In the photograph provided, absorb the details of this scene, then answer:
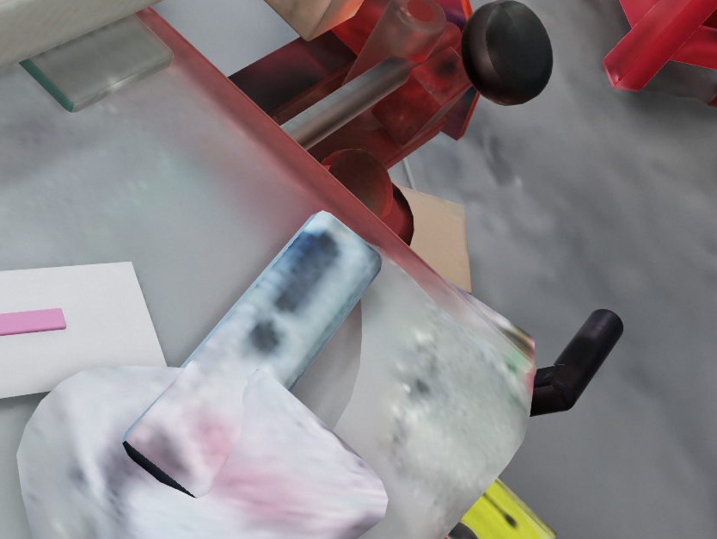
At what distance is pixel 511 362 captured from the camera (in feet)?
0.92

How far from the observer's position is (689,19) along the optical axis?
1.76 m

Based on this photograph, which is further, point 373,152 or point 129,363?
point 373,152

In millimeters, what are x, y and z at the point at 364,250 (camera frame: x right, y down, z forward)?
(2, -5, 260)

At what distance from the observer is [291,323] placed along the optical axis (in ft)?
0.78

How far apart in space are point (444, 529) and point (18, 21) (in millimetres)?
153

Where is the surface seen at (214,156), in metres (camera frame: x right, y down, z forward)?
(-0.039, -0.030, 0.273)

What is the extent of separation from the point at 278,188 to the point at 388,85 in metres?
0.13

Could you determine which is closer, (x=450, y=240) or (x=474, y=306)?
(x=474, y=306)

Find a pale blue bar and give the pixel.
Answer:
(319, 263)

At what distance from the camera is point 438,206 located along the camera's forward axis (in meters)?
1.33

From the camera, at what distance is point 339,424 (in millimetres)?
234

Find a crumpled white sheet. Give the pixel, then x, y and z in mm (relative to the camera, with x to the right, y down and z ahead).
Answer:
(282, 470), at (-16, 42, 214)

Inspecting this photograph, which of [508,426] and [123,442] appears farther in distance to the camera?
[508,426]

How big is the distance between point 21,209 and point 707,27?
175.6 centimetres

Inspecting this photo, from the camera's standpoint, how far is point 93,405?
208mm

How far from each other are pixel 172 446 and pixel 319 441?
0.104 ft

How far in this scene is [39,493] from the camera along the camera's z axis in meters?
0.19

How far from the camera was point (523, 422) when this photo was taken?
0.26 metres
